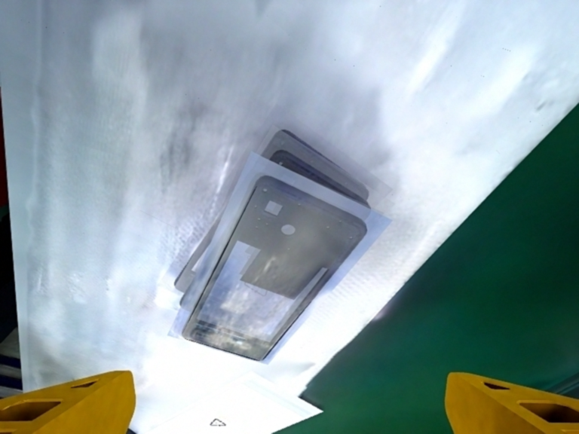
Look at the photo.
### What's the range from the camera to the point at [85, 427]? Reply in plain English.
The scene depth at the point at [85, 427] is 68 millimeters.

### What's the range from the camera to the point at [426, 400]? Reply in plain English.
The scene depth at the point at [426, 400] is 354 millimeters.

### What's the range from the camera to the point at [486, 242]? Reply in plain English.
The scene depth at the point at [486, 242] is 224 millimeters.

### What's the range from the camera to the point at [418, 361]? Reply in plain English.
The scene depth at the point at [418, 361] is 310 millimeters.

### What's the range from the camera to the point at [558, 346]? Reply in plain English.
The scene depth at the point at [558, 346] is 293 millimeters.

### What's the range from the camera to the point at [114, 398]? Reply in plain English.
The scene depth at the point at [114, 398] is 80 millimeters.

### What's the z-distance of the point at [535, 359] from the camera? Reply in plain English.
The depth of the point at [535, 359] is 306 millimeters.

